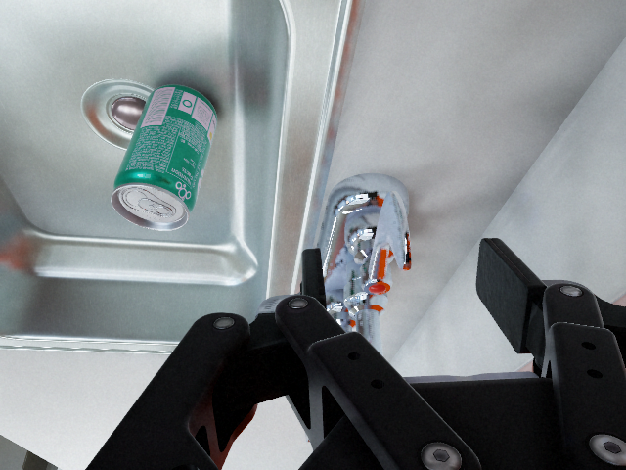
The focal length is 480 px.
(1) Does the extended centerline of the gripper come within 5 centimeters of the can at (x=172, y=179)?
Solution: No.
(2) Q: in the end effector's frame, how should the end effector translate to align with point (x=454, y=55) in cm? Number only. Positive means right and up.
Solution: [4.0, 6.6]
(3) Still short of point (x=530, y=250) after the jaws advance 5 centimeters straight ahead?
Solution: Yes.
(4) Which way to point (x=254, y=159) from the tool tip, left or right?
Solution: left
